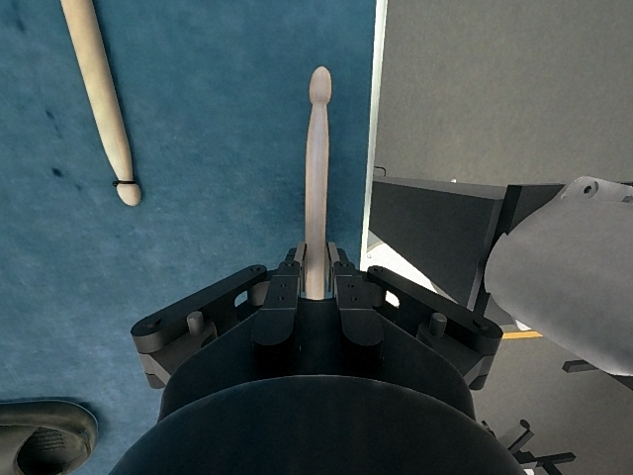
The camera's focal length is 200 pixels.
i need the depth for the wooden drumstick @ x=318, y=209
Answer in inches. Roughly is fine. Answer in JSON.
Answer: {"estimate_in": 5}
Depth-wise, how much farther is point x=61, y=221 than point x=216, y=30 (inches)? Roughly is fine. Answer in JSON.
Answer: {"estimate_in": 1}
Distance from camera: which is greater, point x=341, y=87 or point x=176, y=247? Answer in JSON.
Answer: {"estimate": "point x=176, y=247"}
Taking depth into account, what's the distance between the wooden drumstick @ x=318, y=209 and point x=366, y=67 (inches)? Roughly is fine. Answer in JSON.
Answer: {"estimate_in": 5}
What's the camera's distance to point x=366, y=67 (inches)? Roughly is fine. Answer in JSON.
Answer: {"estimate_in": 6}
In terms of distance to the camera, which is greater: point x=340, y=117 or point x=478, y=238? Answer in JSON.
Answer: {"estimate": "point x=478, y=238"}
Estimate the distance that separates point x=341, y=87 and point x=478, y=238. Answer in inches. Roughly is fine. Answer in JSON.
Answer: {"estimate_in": 9}
